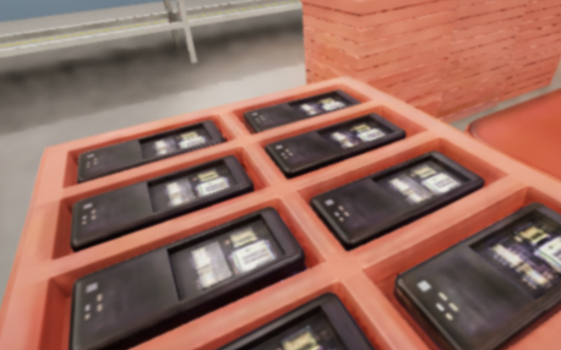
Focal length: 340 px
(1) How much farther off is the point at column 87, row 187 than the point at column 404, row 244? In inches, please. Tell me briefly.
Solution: Around 2.6 inches deeper.
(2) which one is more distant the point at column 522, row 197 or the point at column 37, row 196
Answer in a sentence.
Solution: That's the point at column 37, row 196.
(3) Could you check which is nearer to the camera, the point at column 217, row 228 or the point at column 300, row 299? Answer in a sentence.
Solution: The point at column 300, row 299 is the nearer one.
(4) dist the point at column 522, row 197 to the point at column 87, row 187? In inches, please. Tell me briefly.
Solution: Straight line: 11.3 inches.
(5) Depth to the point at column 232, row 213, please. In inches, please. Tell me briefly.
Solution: Approximately 8.3 inches.
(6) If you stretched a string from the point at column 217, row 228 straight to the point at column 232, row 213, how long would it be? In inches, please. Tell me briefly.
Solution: 0.5 inches
